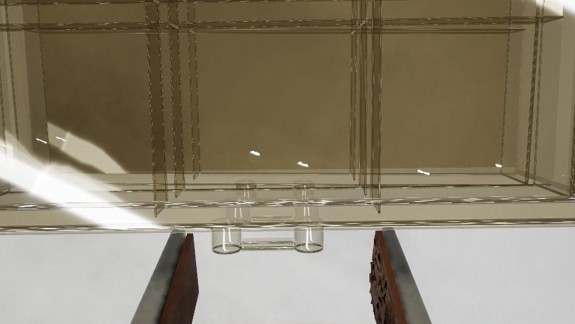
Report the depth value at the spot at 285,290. About 26.0 cm.
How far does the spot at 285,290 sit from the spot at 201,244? About 4.7 cm.
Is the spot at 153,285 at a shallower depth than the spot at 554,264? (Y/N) Y.
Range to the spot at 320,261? About 25.8 cm.
